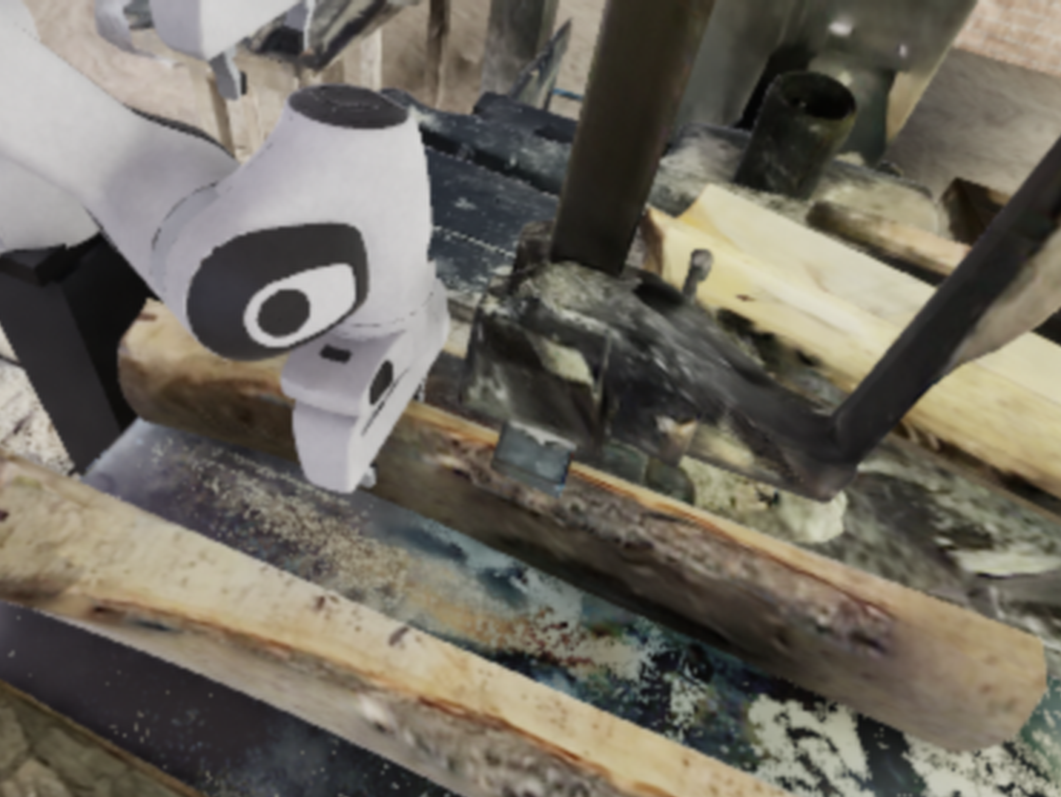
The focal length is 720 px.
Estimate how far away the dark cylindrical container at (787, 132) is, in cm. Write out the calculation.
Actual span ≈ 11.2 cm
Opposite edges: (757, 120), (836, 151)
Apparent span = sqrt((836 - 757)^2 + (151 - 120)^2) = 85 px
Distance = focal length * actual span / apparent span = 720 * 11.2 / 85 = 94.9 cm
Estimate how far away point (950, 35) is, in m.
1.110
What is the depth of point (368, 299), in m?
0.468
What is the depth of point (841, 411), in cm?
49.7
